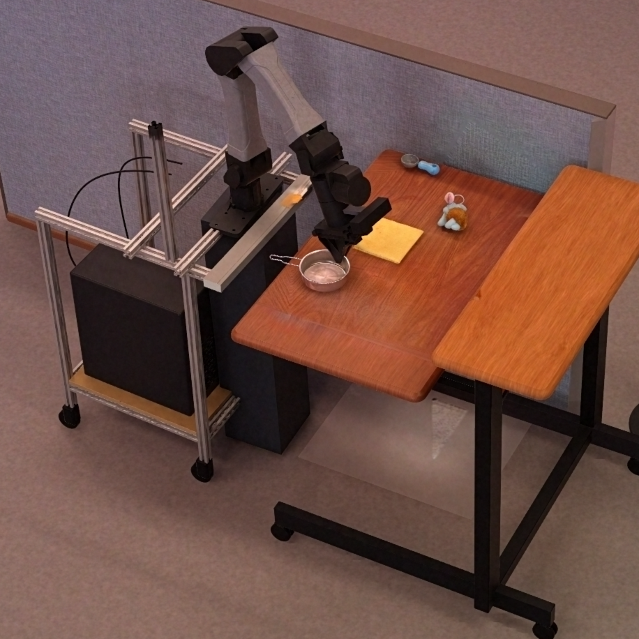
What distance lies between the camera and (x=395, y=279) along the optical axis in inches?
151.13

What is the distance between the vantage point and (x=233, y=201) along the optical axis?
3.992m

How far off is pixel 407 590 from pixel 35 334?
3.875 ft

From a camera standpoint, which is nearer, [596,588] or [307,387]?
[596,588]

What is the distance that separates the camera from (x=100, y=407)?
14.825ft

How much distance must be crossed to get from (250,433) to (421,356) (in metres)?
0.802

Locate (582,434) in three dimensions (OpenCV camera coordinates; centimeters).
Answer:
(56.2, 24.7, 425.5)

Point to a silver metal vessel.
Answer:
[331,278]

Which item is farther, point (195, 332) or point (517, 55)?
point (517, 55)

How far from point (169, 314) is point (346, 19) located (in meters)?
1.800

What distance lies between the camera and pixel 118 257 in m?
4.197

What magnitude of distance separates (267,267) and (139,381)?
44.4 cm

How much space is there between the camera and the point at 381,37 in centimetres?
404.5

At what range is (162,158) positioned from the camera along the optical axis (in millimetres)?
3761

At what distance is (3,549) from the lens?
4.217m

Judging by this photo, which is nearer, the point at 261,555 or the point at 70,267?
the point at 261,555

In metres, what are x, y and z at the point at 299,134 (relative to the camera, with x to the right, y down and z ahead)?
(-0.037, -0.343, 3.681)

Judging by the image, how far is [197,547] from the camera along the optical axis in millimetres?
4194
